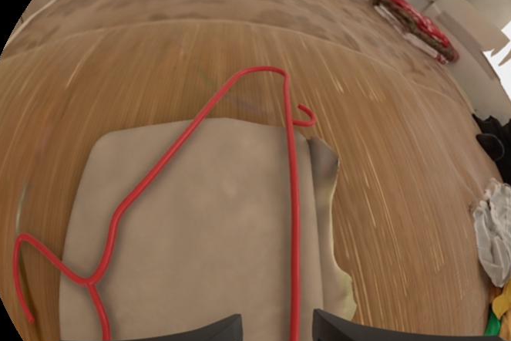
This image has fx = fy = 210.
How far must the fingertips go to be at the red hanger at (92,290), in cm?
The red hanger at (92,290) is 12.0 cm away.
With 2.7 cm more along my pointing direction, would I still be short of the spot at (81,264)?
no
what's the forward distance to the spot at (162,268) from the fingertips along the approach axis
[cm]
The spot at (162,268) is 3.4 cm ahead.
